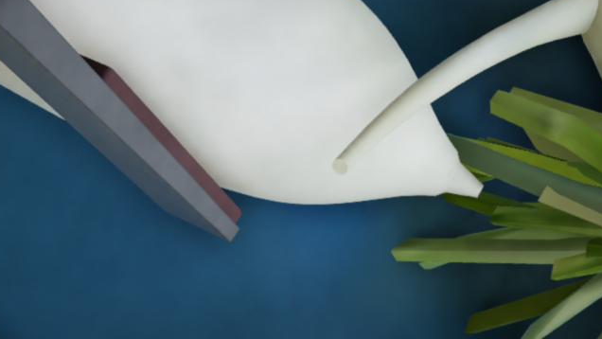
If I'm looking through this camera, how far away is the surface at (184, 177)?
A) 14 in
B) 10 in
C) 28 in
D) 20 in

A)

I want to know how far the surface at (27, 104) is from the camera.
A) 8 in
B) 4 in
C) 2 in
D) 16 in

D)

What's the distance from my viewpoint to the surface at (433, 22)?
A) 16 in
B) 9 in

A)

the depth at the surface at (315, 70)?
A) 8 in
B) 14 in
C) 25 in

B)

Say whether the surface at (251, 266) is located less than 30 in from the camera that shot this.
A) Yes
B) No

A)

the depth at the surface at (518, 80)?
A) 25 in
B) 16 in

B)

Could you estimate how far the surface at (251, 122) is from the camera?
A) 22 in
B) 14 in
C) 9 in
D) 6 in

B)

